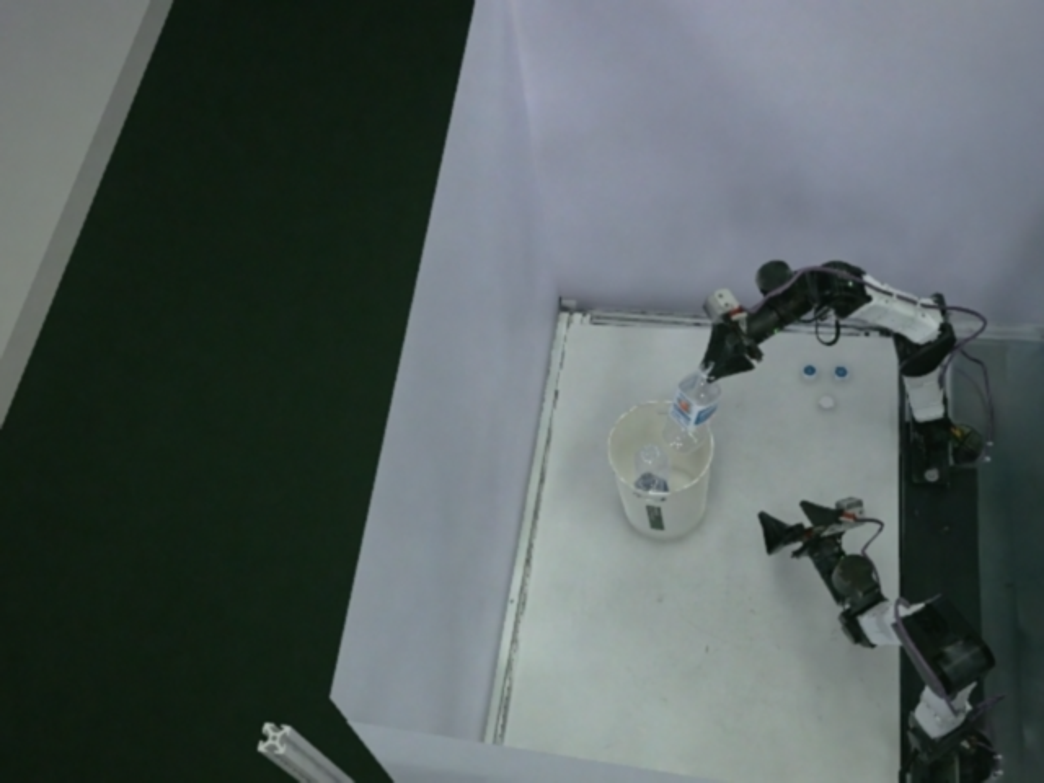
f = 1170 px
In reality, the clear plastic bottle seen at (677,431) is 0.07 meters wide.
